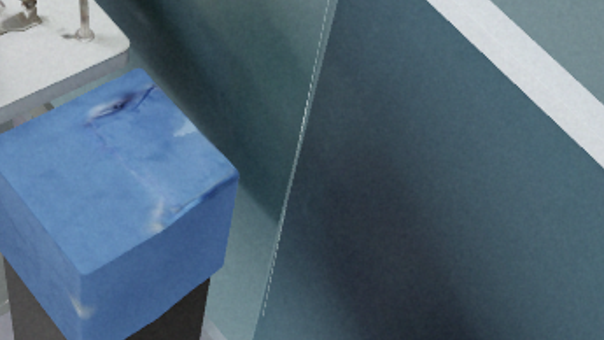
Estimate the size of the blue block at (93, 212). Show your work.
Real size ≈ 40.4 cm
Endpoints: (15, 271), (201, 132)
Apparent size = sqrt((201 - 15)^2 + (271 - 132)^2) = 232 px
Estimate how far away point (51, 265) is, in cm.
165.2
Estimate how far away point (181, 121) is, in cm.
174.6
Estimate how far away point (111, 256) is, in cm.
158.0
